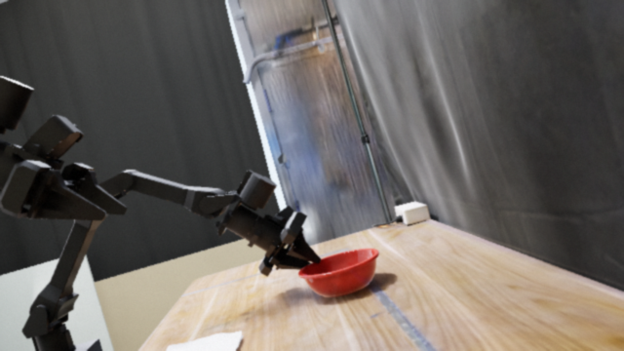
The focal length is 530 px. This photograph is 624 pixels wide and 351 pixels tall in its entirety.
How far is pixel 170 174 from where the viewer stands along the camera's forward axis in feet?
9.117

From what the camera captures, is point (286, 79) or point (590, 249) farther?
point (286, 79)

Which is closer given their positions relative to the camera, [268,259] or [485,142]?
[485,142]

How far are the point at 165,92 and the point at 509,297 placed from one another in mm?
2320

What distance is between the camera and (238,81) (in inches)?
109.62

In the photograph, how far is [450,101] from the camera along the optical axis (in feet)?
3.603

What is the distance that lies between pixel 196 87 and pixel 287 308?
77.25 inches

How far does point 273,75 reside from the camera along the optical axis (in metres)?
2.848

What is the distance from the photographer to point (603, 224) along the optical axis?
2.349ft

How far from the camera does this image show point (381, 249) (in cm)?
132.7

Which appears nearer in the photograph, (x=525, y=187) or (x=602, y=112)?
(x=602, y=112)

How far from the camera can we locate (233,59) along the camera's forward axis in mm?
2781

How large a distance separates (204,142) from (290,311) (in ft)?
6.246

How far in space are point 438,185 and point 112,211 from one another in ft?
2.929

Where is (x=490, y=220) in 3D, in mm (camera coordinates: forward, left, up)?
(1084, -363, -92)

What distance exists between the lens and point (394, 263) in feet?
3.752

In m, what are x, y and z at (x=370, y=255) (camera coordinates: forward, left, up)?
(1.087, -0.118, -0.164)
